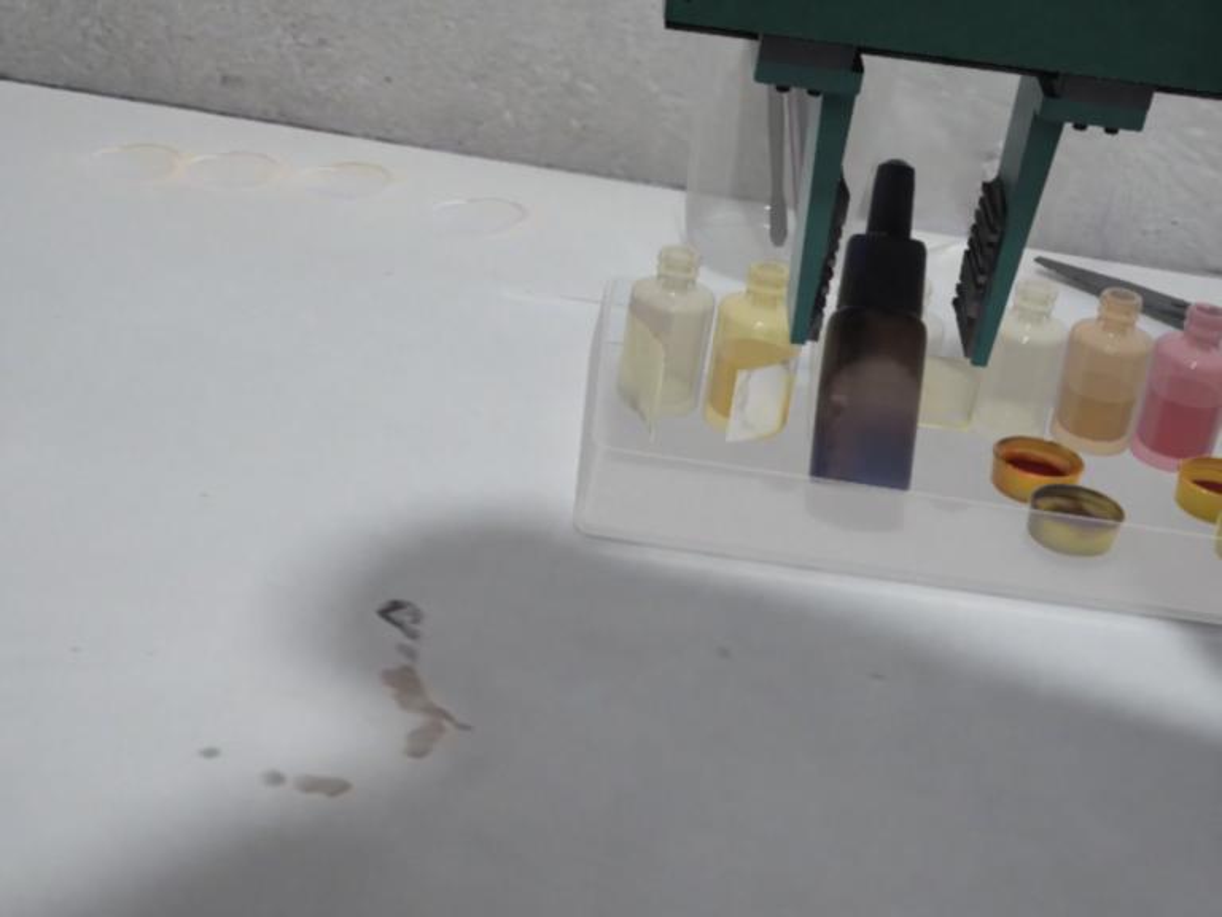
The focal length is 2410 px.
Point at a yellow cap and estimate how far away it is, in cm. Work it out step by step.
Location: (1046, 467)
Edges: (991, 462), (1080, 480)
Size in the image = sqrt((1080 - 991)^2 + (480 - 462)^2) = 91 px
Actual size ≈ 2.6 cm
Distance from the camera = focal length * actual size / size in the image = 2410 * 2.6 / 91 = 68.9 cm
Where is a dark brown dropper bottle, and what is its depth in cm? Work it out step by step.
Location: (874, 449)
Edges: (818, 389), (921, 401)
Size in the image = sqrt((921 - 818)^2 + (401 - 389)^2) = 104 px
Actual size ≈ 2.9 cm
Distance from the camera = focal length * actual size / size in the image = 2410 * 2.9 / 104 = 67.2 cm
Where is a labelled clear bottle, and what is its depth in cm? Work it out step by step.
Location: (648, 379)
Edges: (649, 429), (682, 245)
Size in the image = sqrt((682 - 649)^2 + (429 - 245)^2) = 187 px
Actual size ≈ 5.5 cm
Distance from the camera = focal length * actual size / size in the image = 2410 * 5.5 / 187 = 70.9 cm
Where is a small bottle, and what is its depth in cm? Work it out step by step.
Location: (739, 376)
Edges: (741, 440), (770, 261)
Size in the image = sqrt((770 - 741)^2 + (440 - 261)^2) = 181 px
Actual size ≈ 5.2 cm
Distance from the camera = focal length * actual size / size in the image = 2410 * 5.2 / 181 = 69.2 cm
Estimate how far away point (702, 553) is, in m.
0.645
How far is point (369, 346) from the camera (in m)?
0.732
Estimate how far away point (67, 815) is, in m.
0.505
